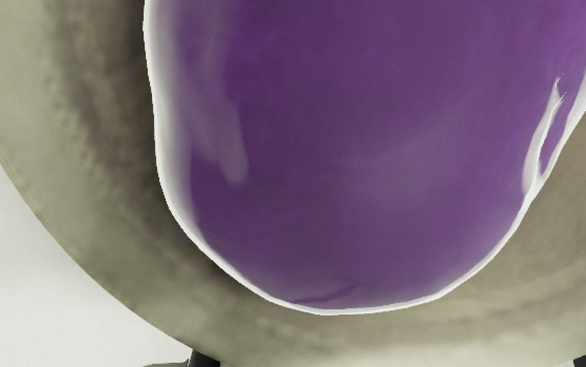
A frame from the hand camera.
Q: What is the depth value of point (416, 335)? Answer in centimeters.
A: Approx. 12.6 centimeters
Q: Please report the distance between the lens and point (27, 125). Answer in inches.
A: Approx. 3.5 inches
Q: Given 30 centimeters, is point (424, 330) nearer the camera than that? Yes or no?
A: Yes
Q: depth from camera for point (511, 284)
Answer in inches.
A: Approx. 5.1 inches
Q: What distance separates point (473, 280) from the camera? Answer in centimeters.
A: Approx. 13.1 centimeters
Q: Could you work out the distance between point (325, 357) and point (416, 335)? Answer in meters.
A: Approx. 0.020 meters
